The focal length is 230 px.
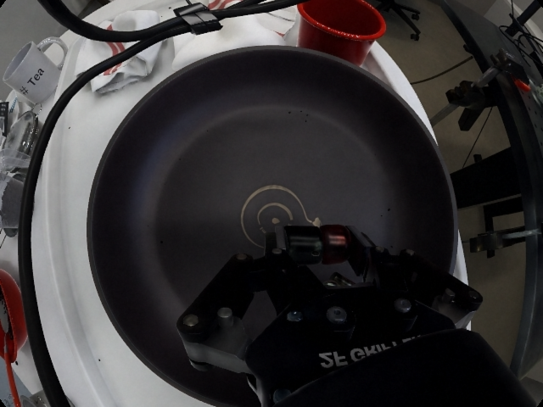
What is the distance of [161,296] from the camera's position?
0.604 ft

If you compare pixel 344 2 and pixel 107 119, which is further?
pixel 107 119

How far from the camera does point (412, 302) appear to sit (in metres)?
0.068

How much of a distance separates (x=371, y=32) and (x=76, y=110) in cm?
39.3

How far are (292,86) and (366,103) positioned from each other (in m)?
0.076

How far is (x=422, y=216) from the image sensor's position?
18.8 cm

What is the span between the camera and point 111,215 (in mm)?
168

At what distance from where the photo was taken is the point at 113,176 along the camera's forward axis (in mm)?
167

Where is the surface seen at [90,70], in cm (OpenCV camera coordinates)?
(-8.0, -5.8, 6.7)

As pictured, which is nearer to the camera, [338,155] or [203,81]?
[203,81]

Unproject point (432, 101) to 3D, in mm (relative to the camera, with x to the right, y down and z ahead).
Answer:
(999, -635, 1091)

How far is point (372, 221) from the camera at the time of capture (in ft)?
0.673

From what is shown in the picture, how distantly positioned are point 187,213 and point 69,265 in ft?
0.567

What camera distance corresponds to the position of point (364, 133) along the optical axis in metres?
0.214

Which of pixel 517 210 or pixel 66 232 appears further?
pixel 517 210

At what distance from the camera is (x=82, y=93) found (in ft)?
0.758

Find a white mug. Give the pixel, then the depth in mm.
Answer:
(41,86), 211 mm

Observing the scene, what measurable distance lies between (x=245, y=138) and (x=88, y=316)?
0.269 m
